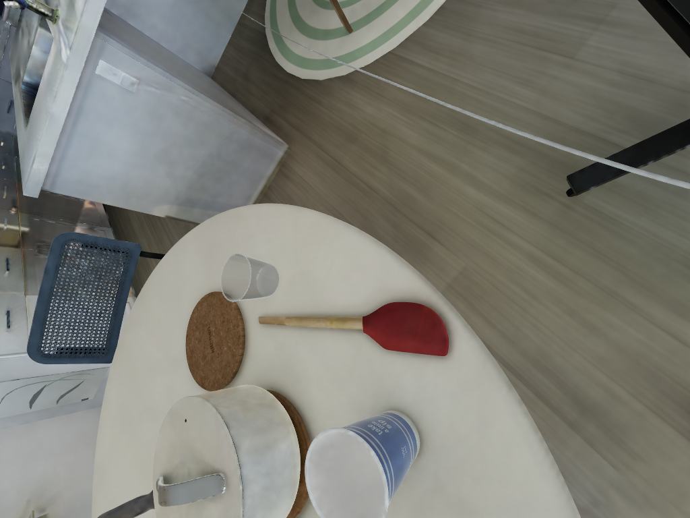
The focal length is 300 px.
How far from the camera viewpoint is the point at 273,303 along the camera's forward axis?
1.681 ft

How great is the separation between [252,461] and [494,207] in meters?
1.03

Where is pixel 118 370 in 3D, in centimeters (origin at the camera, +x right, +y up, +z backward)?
(-63.2, -31.1, -82.7)

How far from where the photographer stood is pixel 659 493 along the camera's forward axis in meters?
0.75

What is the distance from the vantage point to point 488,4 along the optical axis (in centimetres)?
114.6

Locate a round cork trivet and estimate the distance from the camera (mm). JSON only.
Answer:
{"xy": [208, 322], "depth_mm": 596}

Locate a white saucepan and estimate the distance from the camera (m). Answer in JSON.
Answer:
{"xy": [278, 484], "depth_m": 0.363}

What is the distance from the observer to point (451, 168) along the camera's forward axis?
1.15 metres

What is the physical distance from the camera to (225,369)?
0.55 meters

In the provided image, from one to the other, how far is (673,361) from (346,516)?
0.97 meters

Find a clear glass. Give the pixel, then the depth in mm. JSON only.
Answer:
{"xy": [255, 284], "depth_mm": 459}

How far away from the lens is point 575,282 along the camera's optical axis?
89.1cm

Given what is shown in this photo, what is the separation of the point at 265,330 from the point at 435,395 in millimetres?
301

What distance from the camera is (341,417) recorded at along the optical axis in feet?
1.33

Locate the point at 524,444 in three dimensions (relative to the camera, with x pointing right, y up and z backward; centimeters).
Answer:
(17.5, -18.0, -28.8)

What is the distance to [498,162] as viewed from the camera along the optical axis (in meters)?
1.05

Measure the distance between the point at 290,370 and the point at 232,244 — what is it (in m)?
0.28

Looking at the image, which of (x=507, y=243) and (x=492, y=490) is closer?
(x=492, y=490)

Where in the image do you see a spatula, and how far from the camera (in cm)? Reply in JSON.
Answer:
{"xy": [405, 329], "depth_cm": 36.1}

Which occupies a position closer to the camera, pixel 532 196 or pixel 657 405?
pixel 657 405

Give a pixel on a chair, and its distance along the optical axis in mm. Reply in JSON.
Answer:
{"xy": [135, 251], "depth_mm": 1146}

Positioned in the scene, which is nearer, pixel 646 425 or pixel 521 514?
pixel 521 514

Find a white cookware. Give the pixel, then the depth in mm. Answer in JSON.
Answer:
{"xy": [191, 486], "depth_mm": 338}
